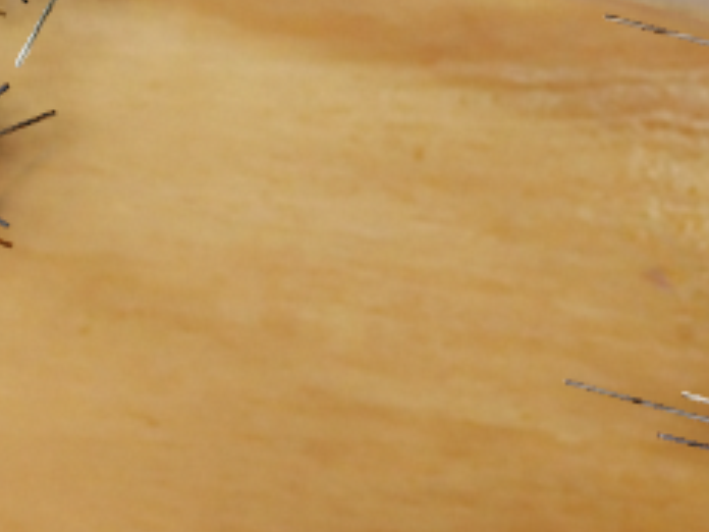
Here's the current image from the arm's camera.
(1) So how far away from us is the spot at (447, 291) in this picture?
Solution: roughly 13.6 cm
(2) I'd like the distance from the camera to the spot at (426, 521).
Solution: roughly 13.5 cm
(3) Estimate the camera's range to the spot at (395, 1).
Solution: roughly 13.8 cm
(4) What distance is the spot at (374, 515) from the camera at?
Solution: roughly 13.5 cm
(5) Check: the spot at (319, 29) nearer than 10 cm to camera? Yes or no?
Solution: no
